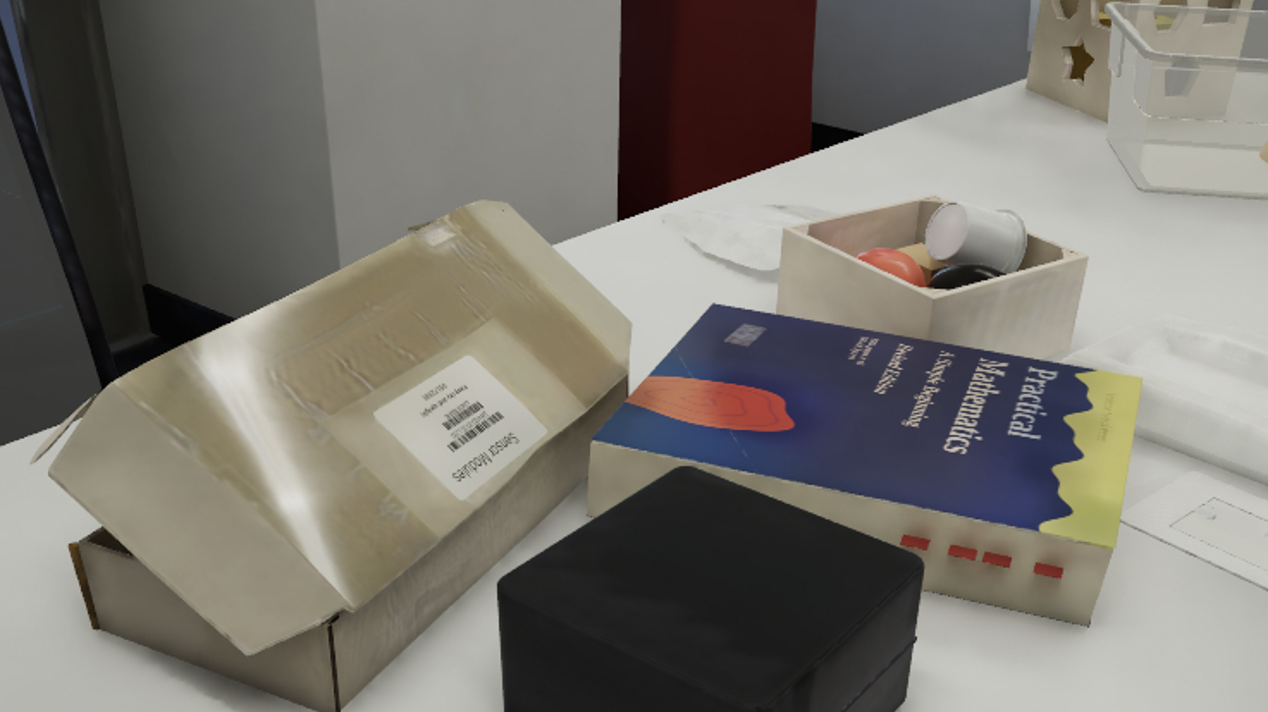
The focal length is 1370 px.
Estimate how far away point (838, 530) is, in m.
0.529
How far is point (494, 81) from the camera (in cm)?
229.6
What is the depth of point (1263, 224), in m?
1.074
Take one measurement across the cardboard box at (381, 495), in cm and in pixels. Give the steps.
Actual size ≈ 14.7 cm
Opposite edges: (221, 326), (469, 588)
Size in pixels = √((469 - 221)² + (588 - 326)²) = 361 px
